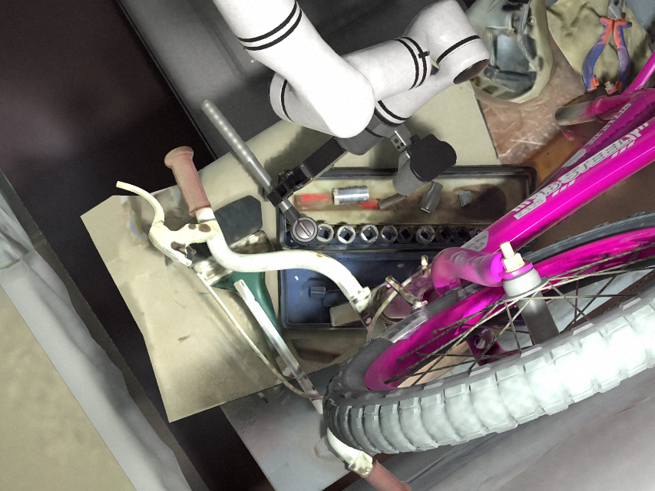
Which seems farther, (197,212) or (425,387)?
(197,212)

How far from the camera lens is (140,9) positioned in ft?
7.674

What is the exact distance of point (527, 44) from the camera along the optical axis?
6.048ft

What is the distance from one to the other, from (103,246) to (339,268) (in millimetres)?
354

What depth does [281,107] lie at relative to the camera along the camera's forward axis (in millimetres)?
1429

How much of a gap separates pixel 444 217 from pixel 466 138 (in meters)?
0.116

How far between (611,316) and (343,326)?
770 mm

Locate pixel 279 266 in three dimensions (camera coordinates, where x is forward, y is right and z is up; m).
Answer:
(1.655, -0.057, -0.025)

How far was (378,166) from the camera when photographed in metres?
1.831

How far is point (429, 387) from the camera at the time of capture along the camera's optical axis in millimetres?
1078

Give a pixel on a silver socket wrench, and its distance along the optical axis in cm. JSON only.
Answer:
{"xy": [210, 110], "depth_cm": 175.5}

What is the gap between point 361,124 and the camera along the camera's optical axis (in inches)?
55.19

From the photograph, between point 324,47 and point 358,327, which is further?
point 358,327

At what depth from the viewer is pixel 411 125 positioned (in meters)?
1.840

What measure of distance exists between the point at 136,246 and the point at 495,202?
47.3 centimetres

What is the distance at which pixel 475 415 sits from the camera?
3.429ft

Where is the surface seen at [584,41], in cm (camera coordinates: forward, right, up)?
(185.6, 34.4, 27.4)

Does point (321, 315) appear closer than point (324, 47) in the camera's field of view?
No
